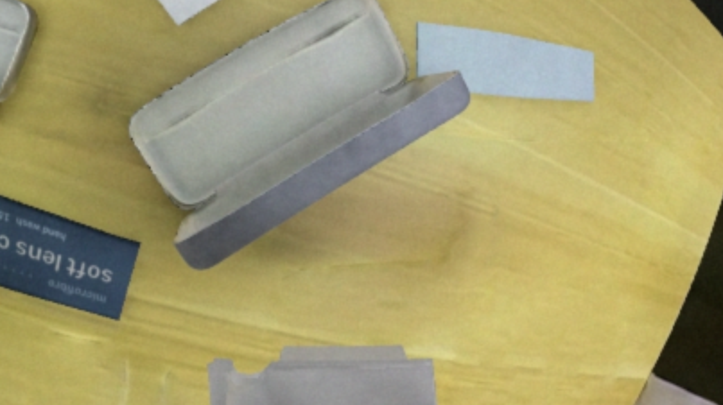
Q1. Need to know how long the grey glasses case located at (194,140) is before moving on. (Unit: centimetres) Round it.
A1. 16 cm

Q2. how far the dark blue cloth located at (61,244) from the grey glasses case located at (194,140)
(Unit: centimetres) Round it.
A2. 10 cm

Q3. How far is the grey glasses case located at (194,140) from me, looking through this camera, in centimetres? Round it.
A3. 26 cm

